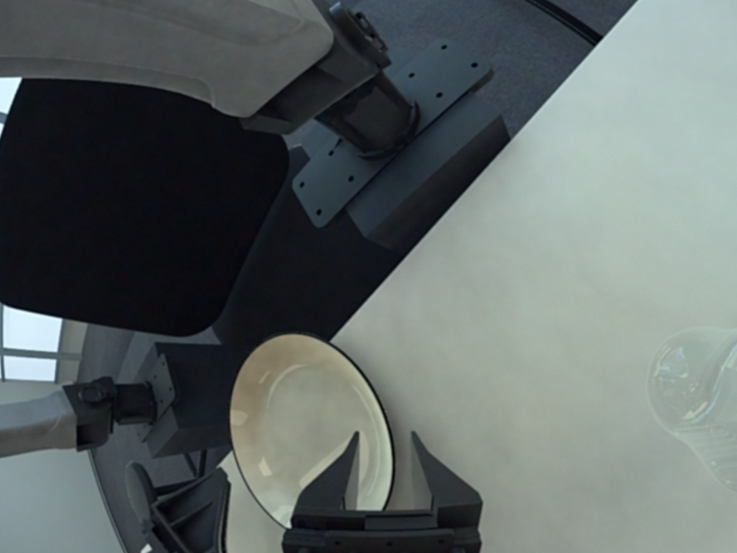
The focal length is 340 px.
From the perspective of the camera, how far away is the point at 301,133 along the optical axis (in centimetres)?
150.8

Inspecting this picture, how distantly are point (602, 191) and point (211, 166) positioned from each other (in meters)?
0.54

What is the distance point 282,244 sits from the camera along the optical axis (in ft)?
2.10

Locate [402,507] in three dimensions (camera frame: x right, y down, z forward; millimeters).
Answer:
(26, 181, 227)

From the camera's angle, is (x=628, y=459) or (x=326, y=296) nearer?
(x=628, y=459)

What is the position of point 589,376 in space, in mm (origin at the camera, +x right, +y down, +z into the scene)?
(138, 62, 178)

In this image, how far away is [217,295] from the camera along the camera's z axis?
0.64 meters

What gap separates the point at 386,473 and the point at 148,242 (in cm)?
51.6

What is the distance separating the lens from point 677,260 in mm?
156

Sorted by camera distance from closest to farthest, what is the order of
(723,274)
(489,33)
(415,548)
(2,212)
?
(415,548) → (723,274) → (2,212) → (489,33)

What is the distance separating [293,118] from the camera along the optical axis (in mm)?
180

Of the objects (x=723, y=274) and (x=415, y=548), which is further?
(x=723, y=274)

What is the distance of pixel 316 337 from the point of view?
0.25 m

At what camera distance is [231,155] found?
20.78 inches

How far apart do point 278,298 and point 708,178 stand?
62.8 centimetres

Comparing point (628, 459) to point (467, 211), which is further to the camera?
point (467, 211)

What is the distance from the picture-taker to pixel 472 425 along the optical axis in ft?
0.70

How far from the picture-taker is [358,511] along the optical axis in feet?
0.39

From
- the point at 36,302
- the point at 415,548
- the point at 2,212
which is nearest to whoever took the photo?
the point at 415,548

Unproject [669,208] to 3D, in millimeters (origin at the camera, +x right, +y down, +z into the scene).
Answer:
(197, -47, 162)

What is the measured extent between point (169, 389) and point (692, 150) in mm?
600

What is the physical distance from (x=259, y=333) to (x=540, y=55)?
1.26m

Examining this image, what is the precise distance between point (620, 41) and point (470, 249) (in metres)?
0.23
